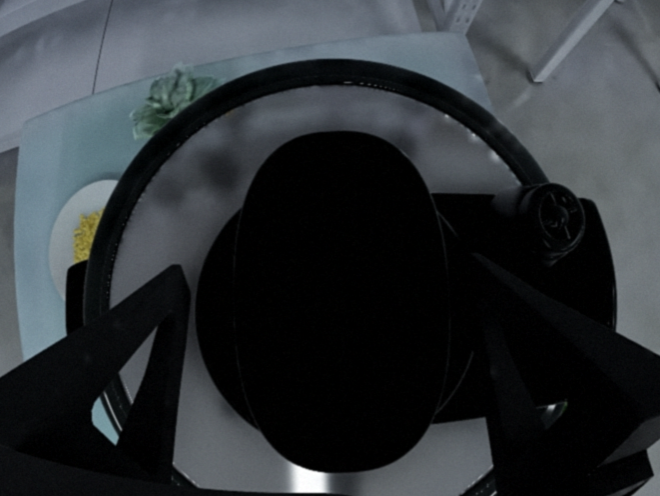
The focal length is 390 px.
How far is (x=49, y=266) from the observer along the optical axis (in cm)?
38.6

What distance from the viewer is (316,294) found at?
0.318 feet

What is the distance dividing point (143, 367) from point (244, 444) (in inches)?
2.05

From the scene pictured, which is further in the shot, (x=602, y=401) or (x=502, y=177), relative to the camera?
(x=502, y=177)

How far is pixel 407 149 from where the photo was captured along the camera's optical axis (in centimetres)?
15.4

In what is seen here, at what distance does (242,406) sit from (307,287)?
5.9 cm

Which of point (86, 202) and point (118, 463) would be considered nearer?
point (118, 463)

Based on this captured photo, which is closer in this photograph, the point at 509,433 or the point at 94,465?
the point at 94,465

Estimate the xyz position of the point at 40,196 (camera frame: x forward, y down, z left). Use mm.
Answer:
(398, -66, 370)

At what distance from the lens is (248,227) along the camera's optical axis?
0.104 meters

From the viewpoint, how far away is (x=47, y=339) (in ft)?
1.226

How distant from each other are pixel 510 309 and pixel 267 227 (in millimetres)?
66

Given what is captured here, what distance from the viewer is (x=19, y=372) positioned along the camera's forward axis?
0.055 metres

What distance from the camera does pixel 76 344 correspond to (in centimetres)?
6.7

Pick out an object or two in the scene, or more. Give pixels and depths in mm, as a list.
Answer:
- white plate [65,254]: 380 mm

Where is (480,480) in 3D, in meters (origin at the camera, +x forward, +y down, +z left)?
(0.140, 0.101, -0.066)

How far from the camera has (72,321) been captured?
185 mm

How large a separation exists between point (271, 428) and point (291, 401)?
0.011 m
